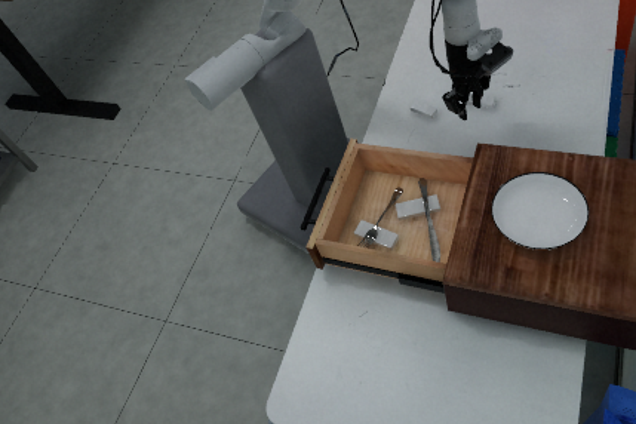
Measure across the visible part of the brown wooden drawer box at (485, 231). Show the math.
Actual size: about 36.9 cm
Opposite edges: (477, 316), (495, 145)
Apparent size = sqrt((495 - 477)^2 + (316 - 145)^2) = 172 px
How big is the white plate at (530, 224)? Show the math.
Actual size: about 17.9 cm
Opposite edges: (491, 211), (588, 211)
Apparent size = 588 - 491 = 97 px
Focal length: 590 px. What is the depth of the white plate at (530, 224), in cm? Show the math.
Distance from the camera = focal length * actual size / apparent size = 590 * 17.9 / 97 = 108.9 cm
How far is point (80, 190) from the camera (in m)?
2.457
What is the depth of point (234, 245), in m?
2.114
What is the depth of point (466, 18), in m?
1.176
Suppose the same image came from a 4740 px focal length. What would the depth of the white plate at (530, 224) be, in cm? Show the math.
Distance from the camera = focal length * actual size / apparent size = 4740 * 17.9 / 97 = 874.7 cm
